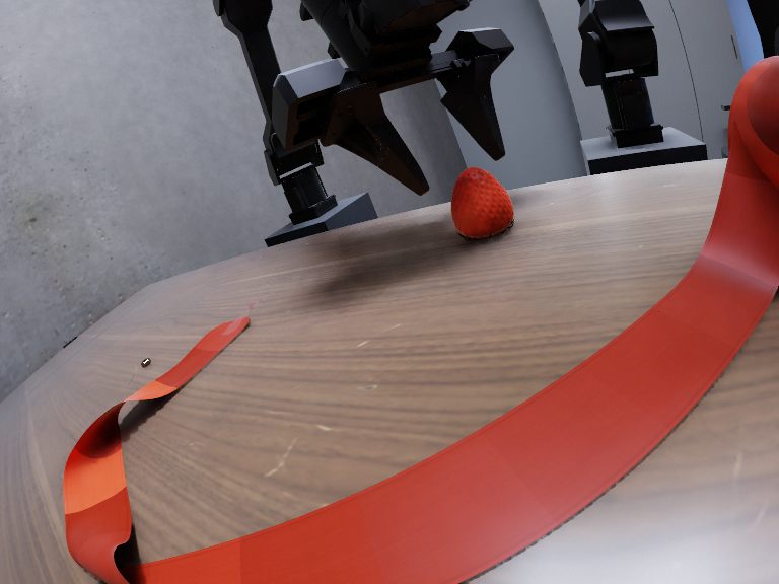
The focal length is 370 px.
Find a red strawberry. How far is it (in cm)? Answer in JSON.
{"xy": [476, 213], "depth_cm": 22.2}
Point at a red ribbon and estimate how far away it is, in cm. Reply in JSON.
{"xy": [521, 471], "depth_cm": 8.4}
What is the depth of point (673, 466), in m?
0.06
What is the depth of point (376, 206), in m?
1.68
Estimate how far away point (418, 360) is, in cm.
14.7
